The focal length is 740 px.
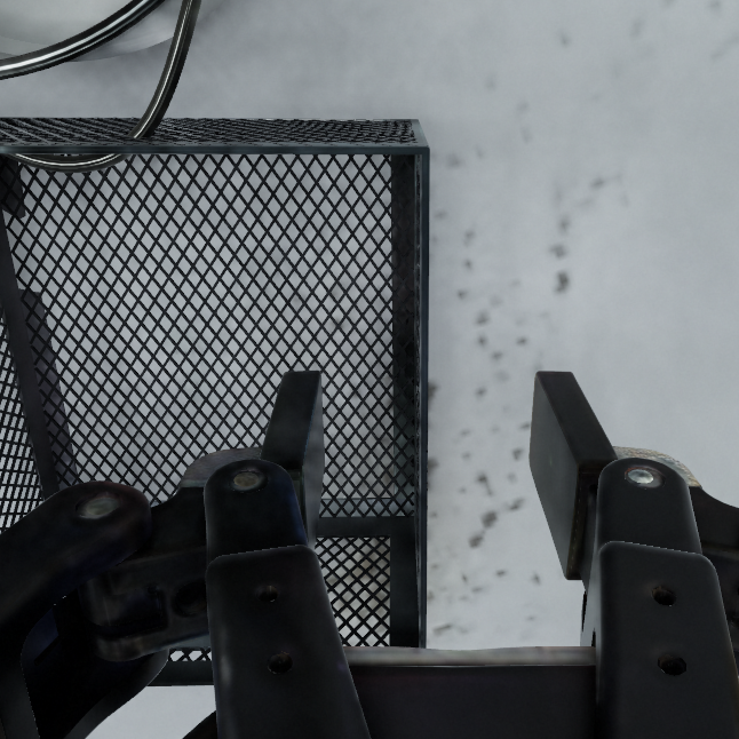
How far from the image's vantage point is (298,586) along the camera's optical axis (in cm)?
7.6

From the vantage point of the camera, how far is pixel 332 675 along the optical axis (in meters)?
0.07

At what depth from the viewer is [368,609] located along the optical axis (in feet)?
0.57

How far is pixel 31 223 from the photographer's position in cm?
17.8

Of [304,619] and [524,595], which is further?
[524,595]

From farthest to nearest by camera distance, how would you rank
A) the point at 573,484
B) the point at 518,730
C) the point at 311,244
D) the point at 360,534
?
1. the point at 360,534
2. the point at 311,244
3. the point at 573,484
4. the point at 518,730

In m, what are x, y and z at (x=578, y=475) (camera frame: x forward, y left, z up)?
(0.110, -0.031, -0.016)

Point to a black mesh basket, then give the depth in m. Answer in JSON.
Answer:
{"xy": [412, 331], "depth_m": 0.186}

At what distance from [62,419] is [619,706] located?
17.2 cm

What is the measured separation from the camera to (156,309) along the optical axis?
0.19m

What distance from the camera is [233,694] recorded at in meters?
0.06

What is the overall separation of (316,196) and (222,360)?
49mm

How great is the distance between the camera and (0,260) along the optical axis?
0.18 meters

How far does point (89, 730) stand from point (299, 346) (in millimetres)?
108

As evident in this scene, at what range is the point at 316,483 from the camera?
130mm

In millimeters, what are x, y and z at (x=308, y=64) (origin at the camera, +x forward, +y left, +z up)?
(163, 14, 68)

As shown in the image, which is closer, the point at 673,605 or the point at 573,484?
the point at 673,605

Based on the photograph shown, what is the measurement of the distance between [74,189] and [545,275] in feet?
0.38
